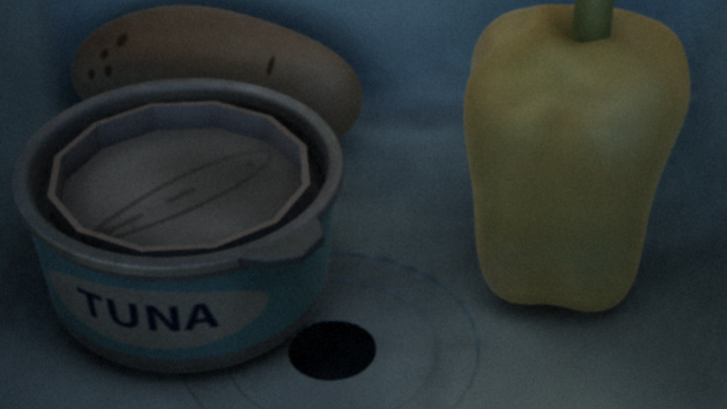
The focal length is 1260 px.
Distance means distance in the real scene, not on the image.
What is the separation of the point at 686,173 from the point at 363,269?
0.08 metres

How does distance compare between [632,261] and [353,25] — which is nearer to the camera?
[632,261]

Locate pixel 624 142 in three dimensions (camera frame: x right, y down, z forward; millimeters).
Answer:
(47, -11, 228)

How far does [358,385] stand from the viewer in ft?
0.83

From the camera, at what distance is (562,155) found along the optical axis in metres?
0.23

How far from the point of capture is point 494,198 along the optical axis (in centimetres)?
24.5

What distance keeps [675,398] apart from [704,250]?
1.65 inches

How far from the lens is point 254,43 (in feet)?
0.97

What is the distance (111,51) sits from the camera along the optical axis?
11.89 inches

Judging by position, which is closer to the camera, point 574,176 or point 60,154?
point 574,176

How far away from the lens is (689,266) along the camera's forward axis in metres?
0.28

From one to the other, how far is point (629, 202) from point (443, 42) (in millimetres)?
102

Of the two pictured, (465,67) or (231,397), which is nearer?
(231,397)

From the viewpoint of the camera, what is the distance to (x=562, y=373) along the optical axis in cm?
25.4

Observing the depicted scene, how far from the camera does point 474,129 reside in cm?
23.8

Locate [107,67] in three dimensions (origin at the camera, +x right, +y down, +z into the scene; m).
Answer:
(-0.061, -0.033, 0.302)

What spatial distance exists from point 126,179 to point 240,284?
1.66 inches
